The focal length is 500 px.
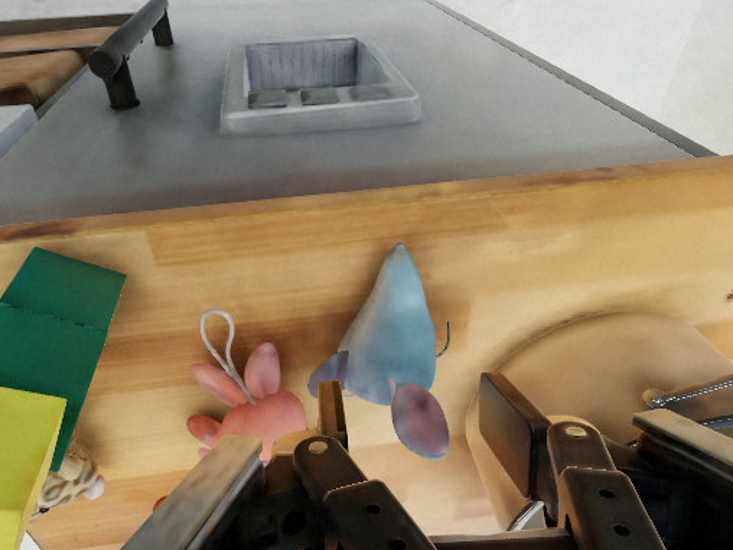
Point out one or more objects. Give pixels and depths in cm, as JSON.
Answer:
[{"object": "salmon pink plush toy", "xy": [270, 417], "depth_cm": 18.6}, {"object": "green block", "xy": [87, 303], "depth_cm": 14.9}, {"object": "light blue plush toy", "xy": [391, 373], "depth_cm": 17.7}]

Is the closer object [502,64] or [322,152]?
[322,152]

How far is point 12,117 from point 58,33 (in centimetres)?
37.5

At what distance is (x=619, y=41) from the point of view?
742 millimetres

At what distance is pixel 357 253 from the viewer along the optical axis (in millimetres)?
181

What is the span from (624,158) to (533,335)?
0.295 ft

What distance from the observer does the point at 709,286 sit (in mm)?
223

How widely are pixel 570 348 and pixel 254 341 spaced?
0.13 m

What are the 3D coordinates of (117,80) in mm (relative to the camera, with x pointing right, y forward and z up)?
(-141, 275, 111)

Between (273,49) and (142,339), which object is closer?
(142,339)

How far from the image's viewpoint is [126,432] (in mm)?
217

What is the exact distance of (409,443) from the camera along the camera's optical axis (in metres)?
0.15

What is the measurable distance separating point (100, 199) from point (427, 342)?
0.14 meters

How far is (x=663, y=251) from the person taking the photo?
20.6 centimetres

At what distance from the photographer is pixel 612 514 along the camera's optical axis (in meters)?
0.09

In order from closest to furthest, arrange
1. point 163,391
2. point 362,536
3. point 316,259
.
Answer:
point 362,536 < point 316,259 < point 163,391

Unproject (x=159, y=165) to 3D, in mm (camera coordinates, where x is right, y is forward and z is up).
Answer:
(-95, 224, 50)

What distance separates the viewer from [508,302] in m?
0.21
